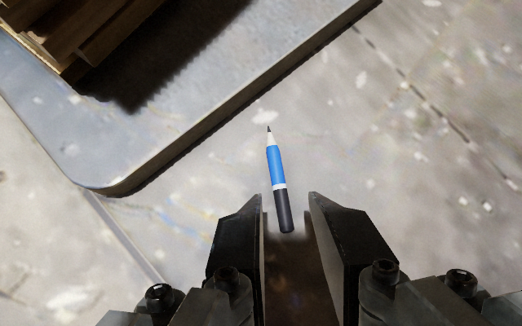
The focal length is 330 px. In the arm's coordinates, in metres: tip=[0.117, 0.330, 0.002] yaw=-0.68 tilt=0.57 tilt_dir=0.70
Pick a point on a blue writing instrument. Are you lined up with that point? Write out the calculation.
Blue writing instrument: pixel (272, 154)
Where the gripper would land: (273, 209)
Gap right in the image ≈ 0.000 m
Gap up in the image ≈ 0.028 m
Image right, in the arm's axes = (cos(yaw), sin(yaw)) = (cos(-0.68), sin(-0.68)) = (0.778, -0.629)
Image up, in the arm's axes = (-sin(yaw), cos(yaw)) = (0.629, 0.778)
Move = gap right * image right + gap up * image up = 0.000 * (0.778, -0.629) + 0.028 * (0.629, 0.778) = (0.018, 0.022) m
Goal = tip + move = (0.117, 0.330) + (0.018, 0.022) = (0.135, 0.352) m
Length of the move = sqrt(0.018^2 + 0.022^2) = 0.028 m
Lined up (within 0.02 m)? 0.028 >= 0.02, so no
